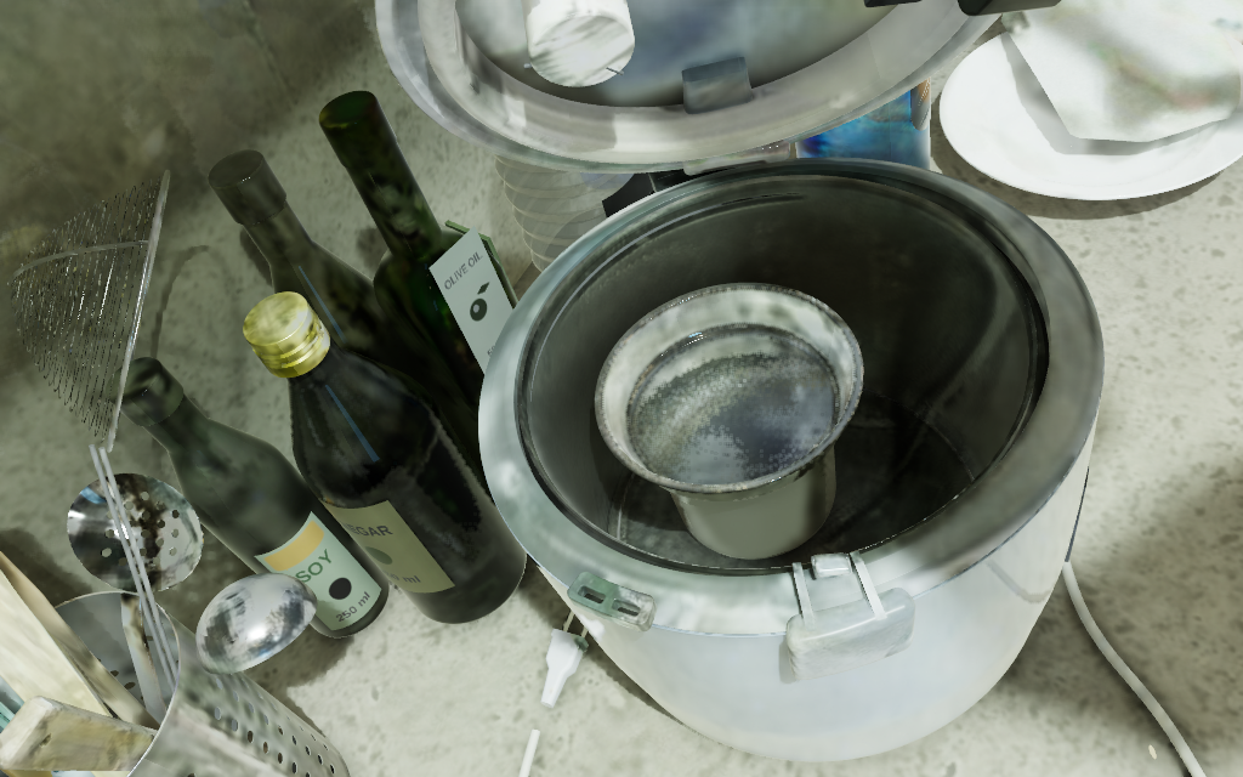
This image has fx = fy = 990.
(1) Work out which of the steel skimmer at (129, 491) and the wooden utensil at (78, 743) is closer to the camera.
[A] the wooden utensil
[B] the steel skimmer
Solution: A
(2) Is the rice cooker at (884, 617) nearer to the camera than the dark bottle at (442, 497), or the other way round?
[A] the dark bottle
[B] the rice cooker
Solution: B
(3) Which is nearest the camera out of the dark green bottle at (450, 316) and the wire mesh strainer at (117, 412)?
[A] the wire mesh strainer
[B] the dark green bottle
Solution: A
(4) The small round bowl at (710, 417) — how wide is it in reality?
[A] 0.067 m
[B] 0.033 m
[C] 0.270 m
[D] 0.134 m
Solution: D
